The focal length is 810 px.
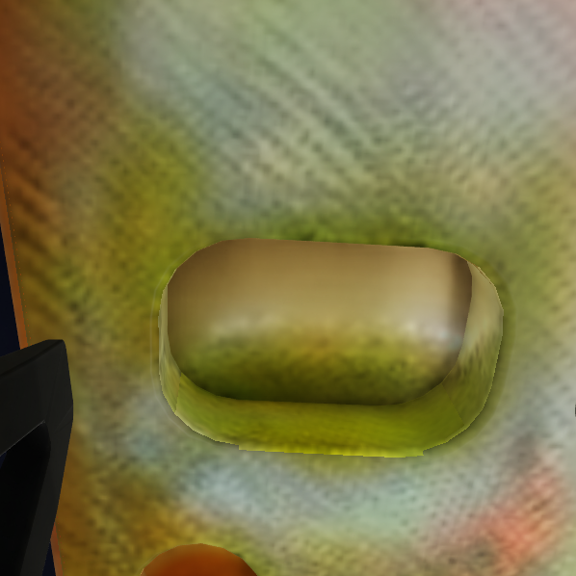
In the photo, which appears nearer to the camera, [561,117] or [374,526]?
[561,117]

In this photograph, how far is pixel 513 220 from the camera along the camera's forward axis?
0.598 ft

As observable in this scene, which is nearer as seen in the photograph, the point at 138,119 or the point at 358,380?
the point at 138,119

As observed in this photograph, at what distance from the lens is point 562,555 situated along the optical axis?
223 millimetres

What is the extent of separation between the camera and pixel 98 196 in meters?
0.18

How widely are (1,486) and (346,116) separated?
0.335ft

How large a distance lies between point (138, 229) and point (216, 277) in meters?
0.04

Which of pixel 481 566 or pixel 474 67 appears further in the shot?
pixel 481 566

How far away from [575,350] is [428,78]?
0.248ft

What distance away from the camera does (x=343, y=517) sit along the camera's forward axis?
0.21 metres

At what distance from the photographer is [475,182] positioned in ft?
0.58

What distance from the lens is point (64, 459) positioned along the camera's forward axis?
12.3 centimetres

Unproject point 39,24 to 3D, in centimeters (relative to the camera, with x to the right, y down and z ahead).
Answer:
(-4.9, -5.2, 16.1)

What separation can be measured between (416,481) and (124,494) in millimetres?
76

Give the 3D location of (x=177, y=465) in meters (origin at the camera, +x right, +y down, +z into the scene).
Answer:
(-0.028, 0.046, 0.207)

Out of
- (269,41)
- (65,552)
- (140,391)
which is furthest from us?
(65,552)

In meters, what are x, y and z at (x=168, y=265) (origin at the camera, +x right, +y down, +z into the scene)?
(-0.027, -0.005, 0.184)

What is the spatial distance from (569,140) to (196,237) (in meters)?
0.08

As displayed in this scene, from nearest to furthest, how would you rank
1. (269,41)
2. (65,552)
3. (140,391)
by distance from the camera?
(269,41), (140,391), (65,552)

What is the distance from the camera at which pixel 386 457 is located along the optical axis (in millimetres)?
208

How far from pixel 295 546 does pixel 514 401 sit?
71 millimetres

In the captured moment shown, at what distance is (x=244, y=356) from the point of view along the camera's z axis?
0.23 meters

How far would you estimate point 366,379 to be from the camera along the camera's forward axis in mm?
230
